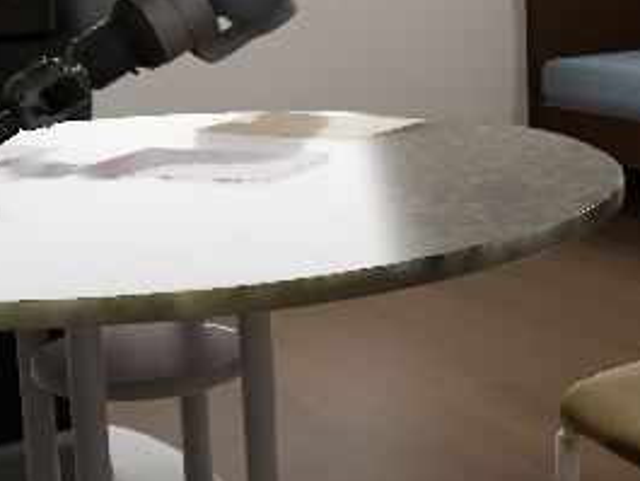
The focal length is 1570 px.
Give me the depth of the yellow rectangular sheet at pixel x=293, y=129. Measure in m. 1.46
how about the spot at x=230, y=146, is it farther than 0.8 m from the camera Yes.
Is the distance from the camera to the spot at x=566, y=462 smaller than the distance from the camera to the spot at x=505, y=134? No.
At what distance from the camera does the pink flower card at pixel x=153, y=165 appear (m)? 1.29
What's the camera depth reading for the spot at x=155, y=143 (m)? 1.43
